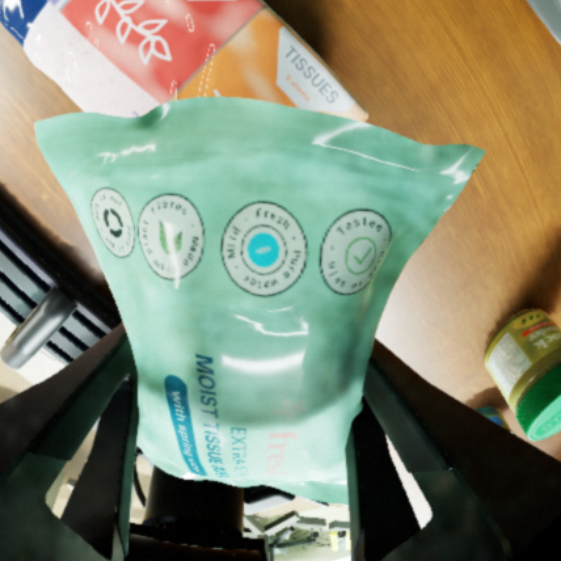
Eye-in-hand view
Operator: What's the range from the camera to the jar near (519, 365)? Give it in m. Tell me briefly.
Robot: Approximately 0.230 m.
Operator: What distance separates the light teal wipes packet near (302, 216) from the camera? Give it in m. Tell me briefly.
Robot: It's 0.057 m away.
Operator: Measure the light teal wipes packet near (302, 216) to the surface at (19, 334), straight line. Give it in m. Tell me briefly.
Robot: Around 0.216 m, point to point.
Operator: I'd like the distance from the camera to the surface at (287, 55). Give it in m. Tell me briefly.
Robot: Roughly 0.107 m.
